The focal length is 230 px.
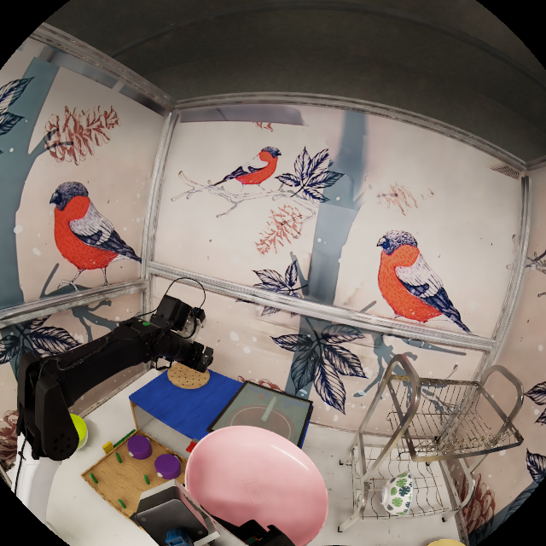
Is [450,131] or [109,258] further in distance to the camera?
[109,258]

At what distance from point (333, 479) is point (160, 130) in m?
1.19

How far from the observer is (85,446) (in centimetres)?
35.4

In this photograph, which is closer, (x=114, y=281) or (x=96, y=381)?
(x=96, y=381)

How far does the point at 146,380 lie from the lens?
0.71m

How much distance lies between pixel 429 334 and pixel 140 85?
43.19 inches

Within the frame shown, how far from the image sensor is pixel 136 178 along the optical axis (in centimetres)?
60.9

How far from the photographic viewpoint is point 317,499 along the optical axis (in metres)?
0.21

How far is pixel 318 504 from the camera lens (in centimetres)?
20.4

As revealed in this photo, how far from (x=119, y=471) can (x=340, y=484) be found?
560 millimetres

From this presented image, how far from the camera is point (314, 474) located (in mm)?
252

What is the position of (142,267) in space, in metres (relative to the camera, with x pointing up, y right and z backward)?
(0.019, -0.452, -0.728)

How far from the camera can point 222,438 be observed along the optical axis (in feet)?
0.86

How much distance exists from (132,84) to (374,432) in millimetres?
1363

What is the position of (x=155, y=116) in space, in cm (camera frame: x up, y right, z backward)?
(51.7, -38.7, -58.5)

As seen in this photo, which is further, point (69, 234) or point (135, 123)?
point (135, 123)

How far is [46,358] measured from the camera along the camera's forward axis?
19.2cm
